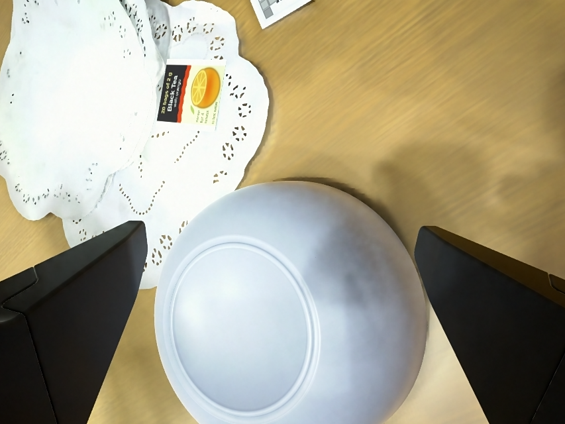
I'd like the distance from the camera to the grey bowl near (267, 295).
a. 8.5 centimetres b. 12.9 centimetres c. 19.6 centimetres
Answer:
c
I want to know how far the grey bowl near (267, 295) is from the tea bag packet near (200, 81).
a. 31.8 centimetres b. 54.3 centimetres c. 18.6 centimetres d. 10.9 centimetres
Answer:
c
Next, the distance between the white paper doily near (191, 189) and pixel (218, 95).
a. 4.3 centimetres b. 7.4 centimetres c. 13.0 centimetres d. 22.7 centimetres
Answer:
b
What is the distance between the camera and the white paper doily near (191, 189)?
a. 54.0 centimetres b. 170.5 centimetres c. 96.0 centimetres d. 30.4 centimetres
Answer:
d
How far apart, point to point, are pixel (320, 130) and pixel (122, 214)?
a. 18.8 centimetres b. 29.2 centimetres c. 45.2 centimetres
Answer:
a
Quick sanity check: the tea bag packet near (200, 81) more than 20 centimetres out from the camera?
a. No b. Yes
Answer:
b
Next: pixel (122, 214) or pixel (270, 54), which is closer to the camera?
a. pixel (270, 54) b. pixel (122, 214)
Answer:
a
